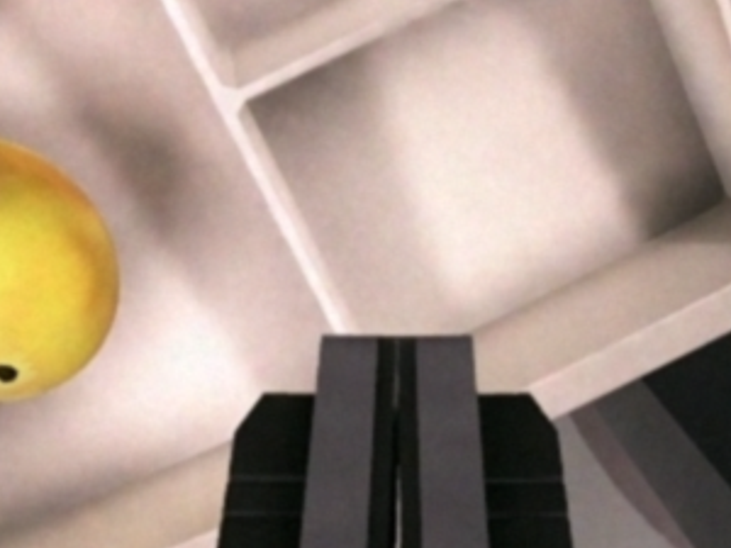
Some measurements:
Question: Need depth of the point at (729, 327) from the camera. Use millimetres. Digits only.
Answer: 204

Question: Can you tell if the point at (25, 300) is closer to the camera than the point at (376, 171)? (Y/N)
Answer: Y.

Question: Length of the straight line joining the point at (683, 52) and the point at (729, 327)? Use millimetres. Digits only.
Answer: 39

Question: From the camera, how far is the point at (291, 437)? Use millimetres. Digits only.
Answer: 133

